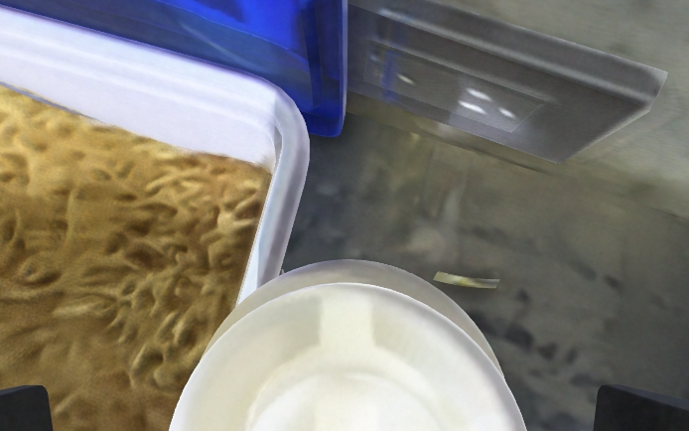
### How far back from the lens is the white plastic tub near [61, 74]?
223 millimetres

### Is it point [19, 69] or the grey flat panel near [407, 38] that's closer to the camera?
The grey flat panel near [407, 38]

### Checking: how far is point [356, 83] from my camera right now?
245 millimetres

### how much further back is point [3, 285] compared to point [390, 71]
37 millimetres

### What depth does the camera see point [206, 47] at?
255 millimetres

